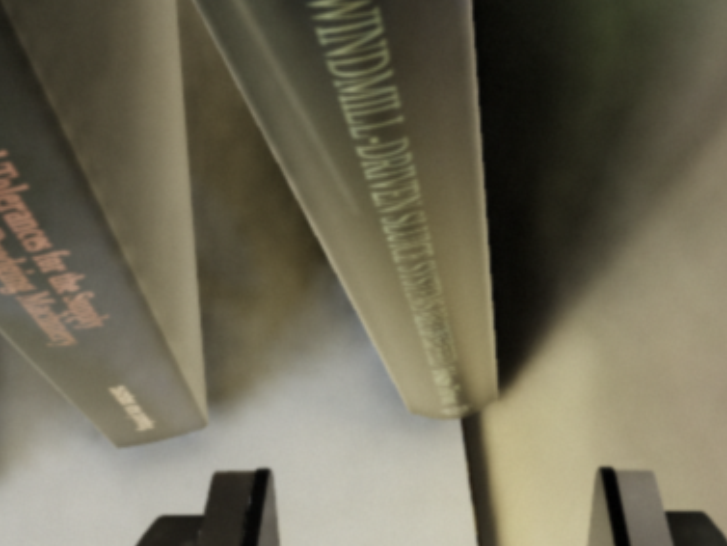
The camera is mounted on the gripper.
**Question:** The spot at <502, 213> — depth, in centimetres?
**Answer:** Roughly 29.2 centimetres.

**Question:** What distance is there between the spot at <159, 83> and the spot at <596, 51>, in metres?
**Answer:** Roughly 0.096 metres.

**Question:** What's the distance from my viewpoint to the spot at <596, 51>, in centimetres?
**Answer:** Roughly 24.7 centimetres.

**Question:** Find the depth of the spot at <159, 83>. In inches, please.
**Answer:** Roughly 9.1 inches.

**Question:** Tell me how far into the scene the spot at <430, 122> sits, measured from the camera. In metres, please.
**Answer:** Roughly 0.118 metres.

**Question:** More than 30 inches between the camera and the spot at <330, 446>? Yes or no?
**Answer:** No.

